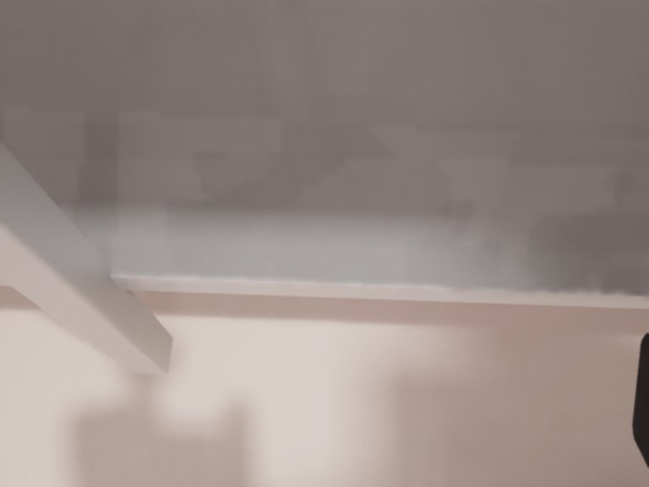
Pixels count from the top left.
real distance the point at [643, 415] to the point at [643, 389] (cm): 0.3
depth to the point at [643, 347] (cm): 8.2
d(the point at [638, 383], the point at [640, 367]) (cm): 0.2
